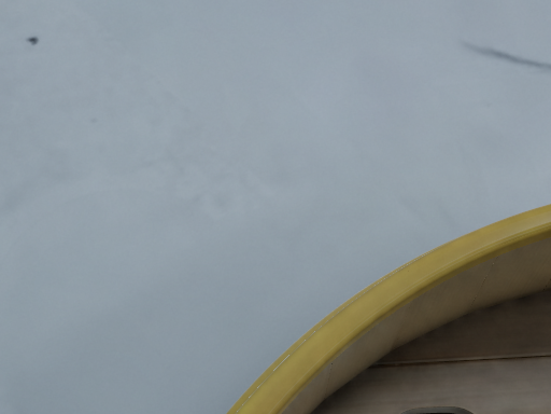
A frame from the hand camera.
### I'd like to know the distance between the spot at 535,113 and the spot at 277,252.
(A) 12.0 centimetres
(B) 8.2 centimetres
(C) 17.6 centimetres
(B)

### depth of the spot at 142,53
(A) 15.7 centimetres
(B) 25.5 centimetres
(B)

### Which has the lower depth value, the spot at 535,113 or the spot at 365,350?
(A) the spot at 535,113
(B) the spot at 365,350
(B)

### What's the depth of the spot at 185,383 in this frame?
(A) 21.0 centimetres
(B) 33.9 centimetres
(A)

### How far back from the lens is the spot at 132,276?
(A) 46.8 centimetres
(B) 22.3 centimetres
(B)

### Relative to the camera, is the spot at 483,281 nearer than the spot at 277,252?
(A) No
(B) Yes
(B)

